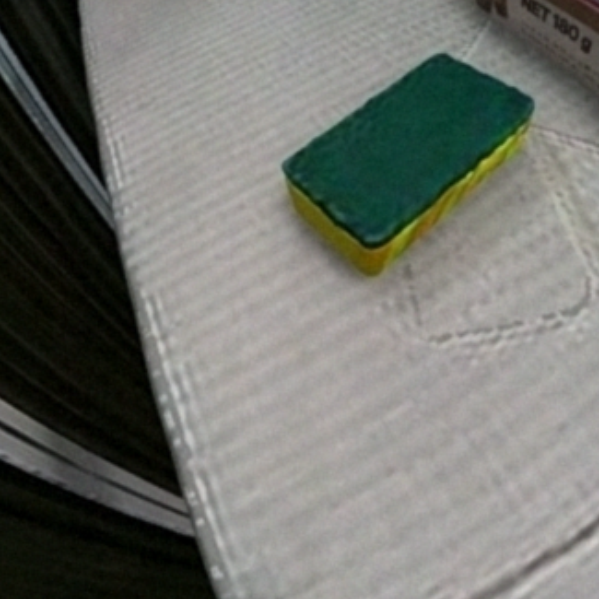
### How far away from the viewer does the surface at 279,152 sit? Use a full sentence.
The photo places the surface at 279,152 at a depth of 11.2 inches.

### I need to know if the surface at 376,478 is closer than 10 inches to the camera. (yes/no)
yes

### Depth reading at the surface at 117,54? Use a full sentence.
The surface at 117,54 appears at a camera distance of 15.1 inches.

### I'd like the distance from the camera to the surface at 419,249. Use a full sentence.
The camera sees the surface at 419,249 at a depth of 9.3 inches.

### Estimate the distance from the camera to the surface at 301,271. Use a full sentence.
In camera coordinates, the surface at 301,271 has a depth of 9.6 inches.

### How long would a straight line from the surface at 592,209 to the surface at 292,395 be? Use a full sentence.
The surface at 592,209 and the surface at 292,395 sit about 5.9 inches from each other.

